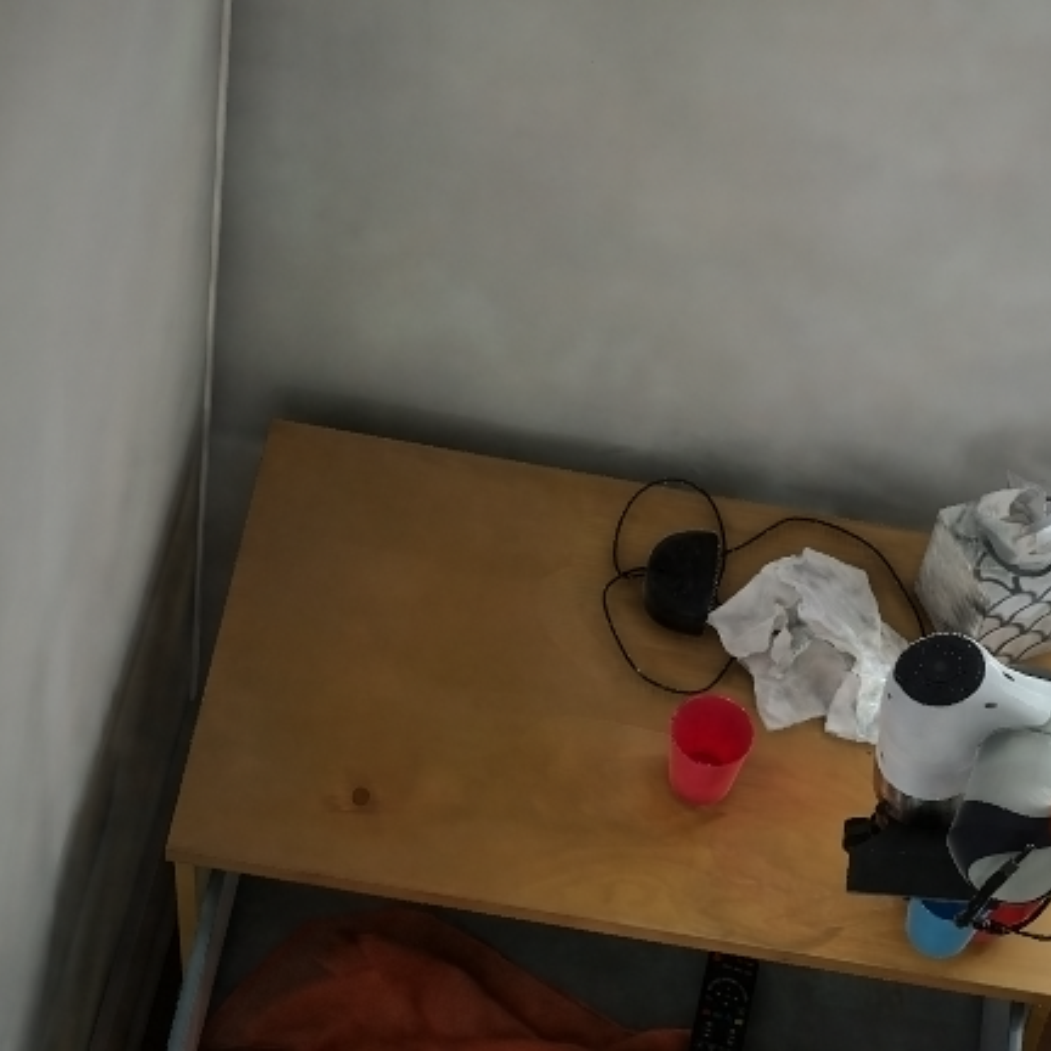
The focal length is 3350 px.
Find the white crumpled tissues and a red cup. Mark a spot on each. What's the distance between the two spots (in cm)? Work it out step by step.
White crumpled tissues: at (825, 636), depth ≈ 308.6 cm
Red cup: at (711, 726), depth ≈ 303.7 cm
Difference across the image ≈ 13.1 cm
Depth difference = 308.6 - 303.7 = 4.9 cm
Straight-line distance = √(difference across the image² + depth difference²) = √(13.1² + 4.9²) = 14.0 cm
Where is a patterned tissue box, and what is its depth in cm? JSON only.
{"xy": [984, 546], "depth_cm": 309.3}
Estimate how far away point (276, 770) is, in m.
2.985
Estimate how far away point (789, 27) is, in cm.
278.6
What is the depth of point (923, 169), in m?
2.904
